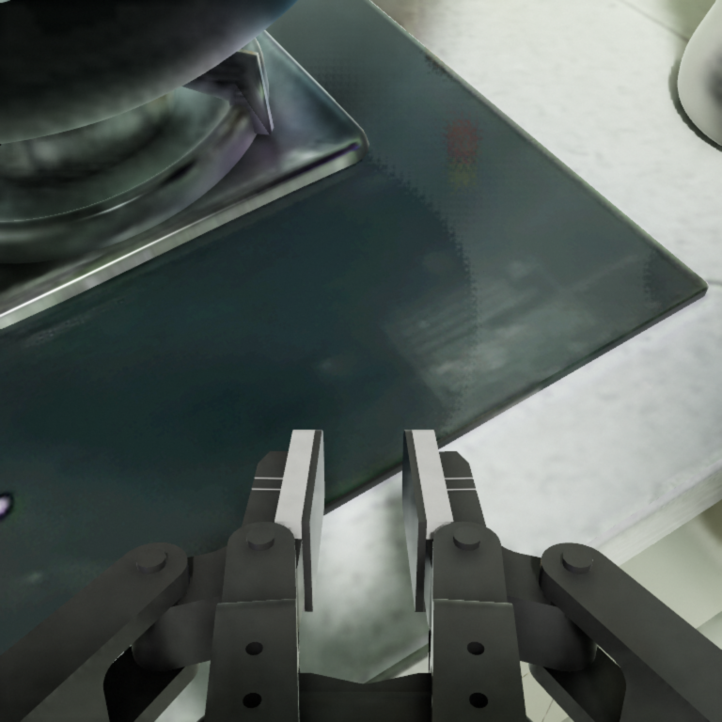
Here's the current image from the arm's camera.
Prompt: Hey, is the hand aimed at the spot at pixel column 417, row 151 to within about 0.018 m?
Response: no

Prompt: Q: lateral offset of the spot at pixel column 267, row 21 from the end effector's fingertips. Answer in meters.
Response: 0.033 m left

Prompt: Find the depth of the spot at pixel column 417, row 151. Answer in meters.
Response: 0.383 m

